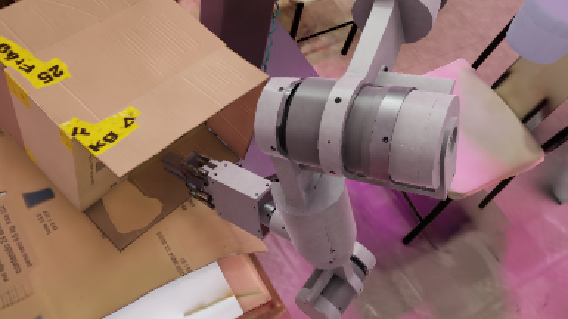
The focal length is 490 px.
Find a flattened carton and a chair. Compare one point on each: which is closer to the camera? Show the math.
Flattened carton: at (55, 272), depth ≈ 80.2 cm
Chair: at (565, 24), depth ≈ 114.7 cm
Depths: 80.2 < 114.7
Closer to the camera: flattened carton
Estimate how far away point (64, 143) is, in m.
0.70
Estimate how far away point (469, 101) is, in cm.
160.7
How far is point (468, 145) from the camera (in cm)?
152.9
